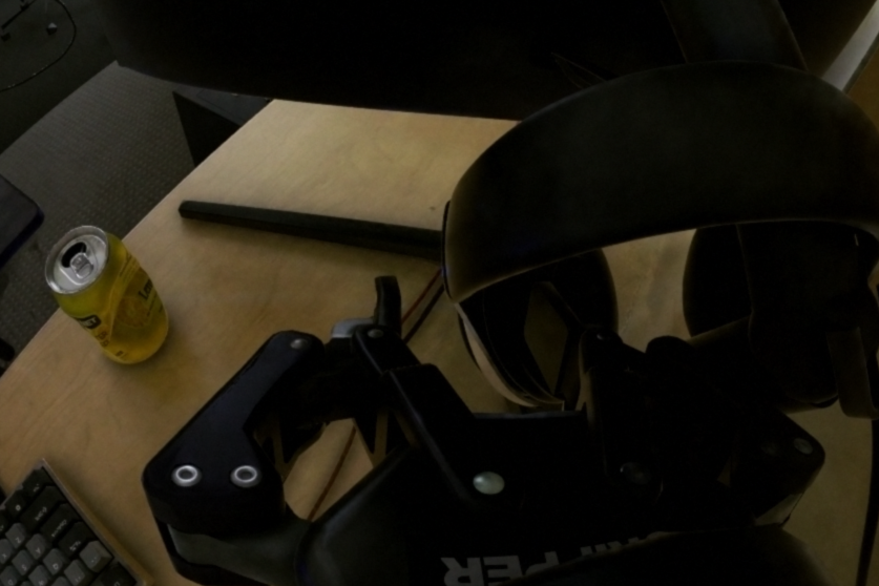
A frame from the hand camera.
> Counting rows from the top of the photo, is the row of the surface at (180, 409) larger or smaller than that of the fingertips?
Larger.
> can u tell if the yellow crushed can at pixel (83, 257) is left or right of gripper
Left.
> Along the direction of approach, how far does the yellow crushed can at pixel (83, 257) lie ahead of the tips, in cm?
12.7 centimeters.
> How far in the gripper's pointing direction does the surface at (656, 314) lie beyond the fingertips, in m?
0.220 meters.
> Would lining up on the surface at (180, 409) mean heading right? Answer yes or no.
No.
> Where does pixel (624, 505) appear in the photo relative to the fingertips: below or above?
Below.
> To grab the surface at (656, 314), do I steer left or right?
Right.
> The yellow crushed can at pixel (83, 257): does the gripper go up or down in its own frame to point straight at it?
Down.
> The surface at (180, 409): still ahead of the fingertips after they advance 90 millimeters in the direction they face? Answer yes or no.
Yes.
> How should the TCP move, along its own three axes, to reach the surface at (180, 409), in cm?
Left by 18.2 centimeters, down by 16.2 centimeters and forward by 14.0 centimeters.
